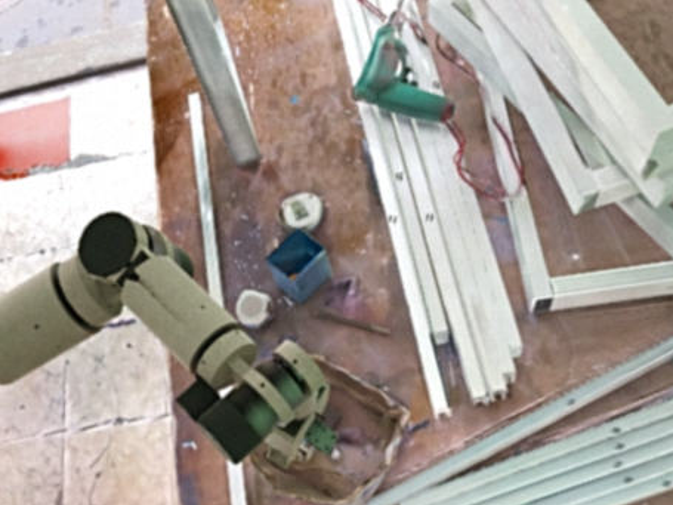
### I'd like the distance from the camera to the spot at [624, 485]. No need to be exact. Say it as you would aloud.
ninety-eight centimetres

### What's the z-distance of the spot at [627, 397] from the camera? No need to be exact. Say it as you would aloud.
one hundred seven centimetres

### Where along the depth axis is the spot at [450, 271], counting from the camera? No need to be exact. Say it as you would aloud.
one hundred fifteen centimetres

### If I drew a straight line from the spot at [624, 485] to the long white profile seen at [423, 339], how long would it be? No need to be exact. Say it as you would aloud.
thirty-two centimetres

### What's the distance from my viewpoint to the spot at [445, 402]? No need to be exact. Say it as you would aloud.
one hundred five centimetres

